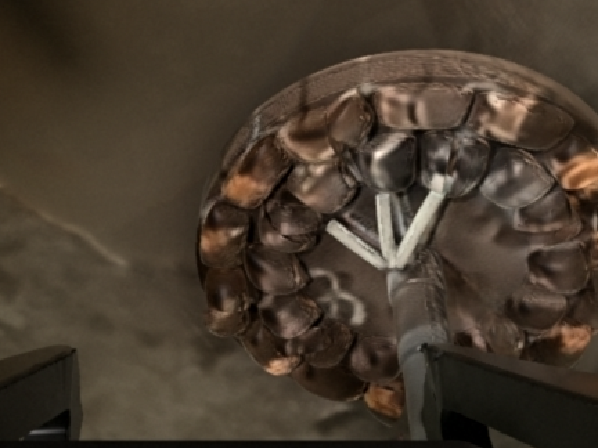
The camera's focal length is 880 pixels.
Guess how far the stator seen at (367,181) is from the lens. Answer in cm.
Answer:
26.3
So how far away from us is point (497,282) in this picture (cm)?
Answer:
29.9
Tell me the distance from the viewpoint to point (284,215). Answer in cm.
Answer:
27.3
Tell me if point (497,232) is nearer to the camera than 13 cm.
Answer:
no
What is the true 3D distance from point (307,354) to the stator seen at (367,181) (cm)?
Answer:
8.4
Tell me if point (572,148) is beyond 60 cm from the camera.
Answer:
no
